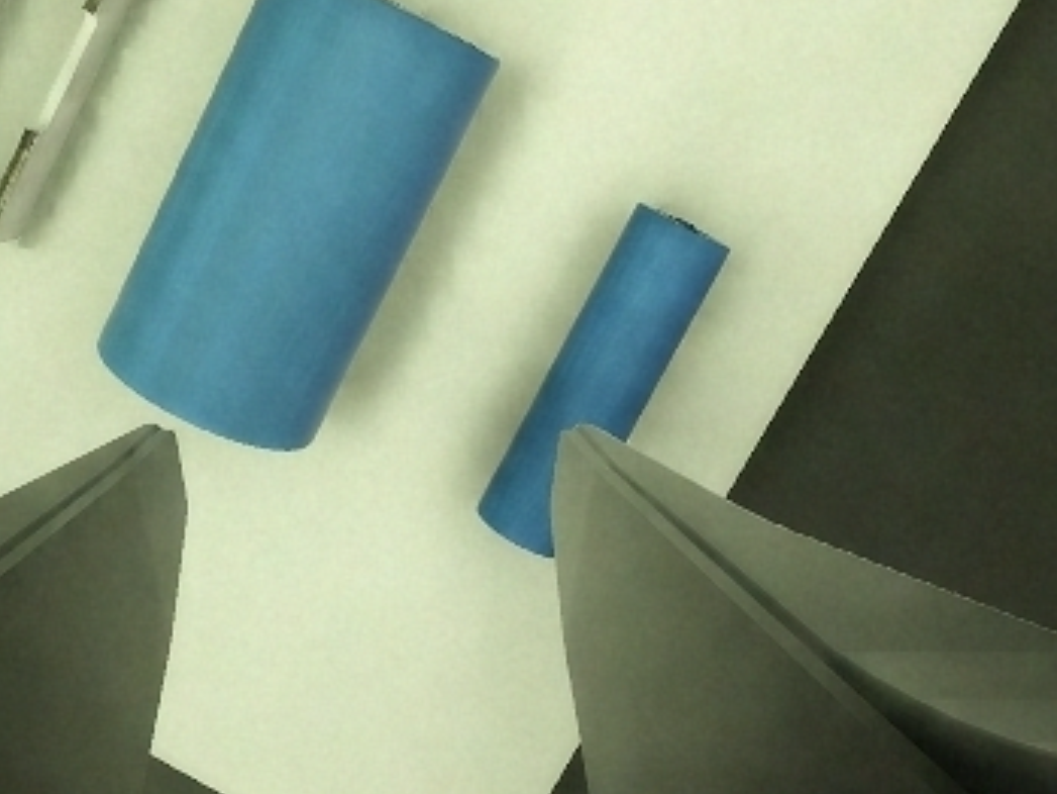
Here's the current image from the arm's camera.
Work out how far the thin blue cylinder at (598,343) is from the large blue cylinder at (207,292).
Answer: 5.3 cm
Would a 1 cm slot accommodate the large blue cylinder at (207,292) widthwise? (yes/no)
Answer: no
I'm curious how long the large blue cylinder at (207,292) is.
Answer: 5.8 cm
